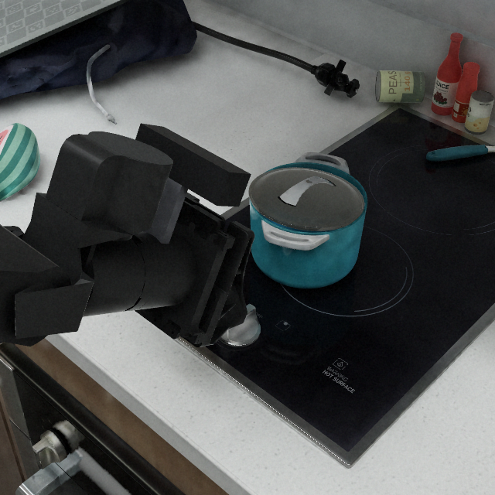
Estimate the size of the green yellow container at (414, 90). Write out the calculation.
True size: about 6.9 cm
Opposite edges: (375, 86), (425, 86)
Apparent size = 425 - 375 = 50 px
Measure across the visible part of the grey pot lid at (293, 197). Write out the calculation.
True size: about 11.2 cm
Opposite edges: (248, 191), (364, 207)
Apparent size = sqrt((364 - 248)^2 + (207 - 191)^2) = 117 px
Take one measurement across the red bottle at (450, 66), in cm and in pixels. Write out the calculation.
True size: about 11.0 cm
Opposite edges: (439, 115), (459, 33)
Apparent size = sqrt((459 - 439)^2 + (115 - 33)^2) = 84 px
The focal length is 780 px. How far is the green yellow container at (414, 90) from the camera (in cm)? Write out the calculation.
Distance = focal length * true size / apparent size = 780 * 6.9 / 50 = 107.6 cm
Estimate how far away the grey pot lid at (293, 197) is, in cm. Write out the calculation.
Distance = focal length * true size / apparent size = 780 * 11.2 / 117 = 74.7 cm
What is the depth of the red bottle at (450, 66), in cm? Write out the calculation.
Distance = focal length * true size / apparent size = 780 * 11.0 / 84 = 102.1 cm
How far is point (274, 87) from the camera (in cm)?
108.5
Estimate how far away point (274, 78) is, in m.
1.10
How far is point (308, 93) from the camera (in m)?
1.07
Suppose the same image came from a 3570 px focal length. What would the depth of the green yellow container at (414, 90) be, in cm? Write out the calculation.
Distance = focal length * true size / apparent size = 3570 * 6.9 / 50 = 492.7 cm
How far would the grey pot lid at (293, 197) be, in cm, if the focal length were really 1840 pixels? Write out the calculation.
Distance = focal length * true size / apparent size = 1840 * 11.2 / 117 = 176.1 cm
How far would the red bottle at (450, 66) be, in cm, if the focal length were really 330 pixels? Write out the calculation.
Distance = focal length * true size / apparent size = 330 * 11.0 / 84 = 43.2 cm
